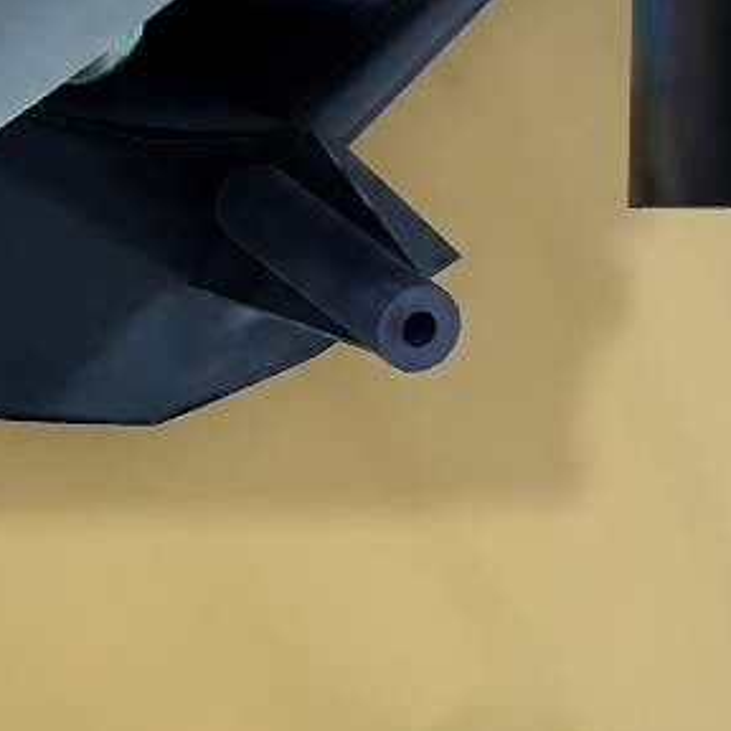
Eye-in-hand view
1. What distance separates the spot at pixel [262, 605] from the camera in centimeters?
20.3
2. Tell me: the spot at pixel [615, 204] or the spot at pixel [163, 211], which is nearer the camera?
spot at pixel [163, 211]
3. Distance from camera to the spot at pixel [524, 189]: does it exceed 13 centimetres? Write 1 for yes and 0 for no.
1
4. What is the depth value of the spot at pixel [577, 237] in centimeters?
20.4
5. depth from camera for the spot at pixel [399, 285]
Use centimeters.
12.9
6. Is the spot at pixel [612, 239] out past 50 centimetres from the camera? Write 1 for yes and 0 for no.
0
